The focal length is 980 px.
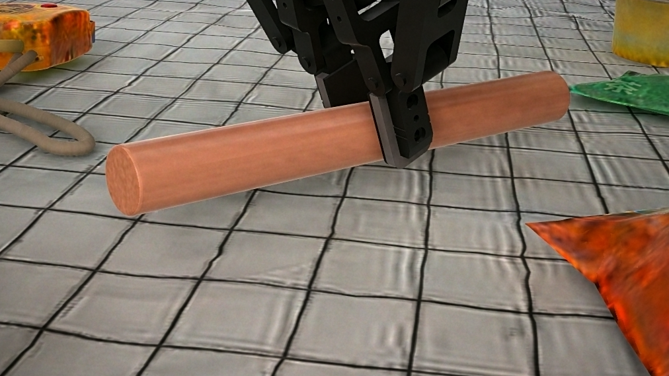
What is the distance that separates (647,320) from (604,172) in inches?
7.34

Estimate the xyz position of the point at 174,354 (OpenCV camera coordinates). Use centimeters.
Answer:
(-4.8, 5.0, 29.6)

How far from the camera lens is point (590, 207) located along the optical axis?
1.416 feet

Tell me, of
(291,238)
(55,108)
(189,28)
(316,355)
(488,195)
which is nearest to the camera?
(316,355)

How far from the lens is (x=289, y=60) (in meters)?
0.693

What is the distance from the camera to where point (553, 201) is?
43.7cm

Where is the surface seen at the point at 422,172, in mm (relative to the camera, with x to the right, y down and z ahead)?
(42, -7, 469)

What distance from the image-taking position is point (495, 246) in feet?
1.269

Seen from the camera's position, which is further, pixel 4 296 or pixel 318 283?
pixel 318 283

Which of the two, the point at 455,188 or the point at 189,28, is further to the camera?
the point at 189,28

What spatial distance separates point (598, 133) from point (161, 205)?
0.946ft

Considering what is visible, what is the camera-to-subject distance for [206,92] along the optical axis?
1.944 ft

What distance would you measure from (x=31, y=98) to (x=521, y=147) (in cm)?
27.6

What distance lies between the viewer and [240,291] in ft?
1.105

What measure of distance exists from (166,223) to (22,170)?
0.090 meters

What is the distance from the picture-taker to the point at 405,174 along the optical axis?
464 millimetres

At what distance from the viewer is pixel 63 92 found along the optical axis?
0.576 m
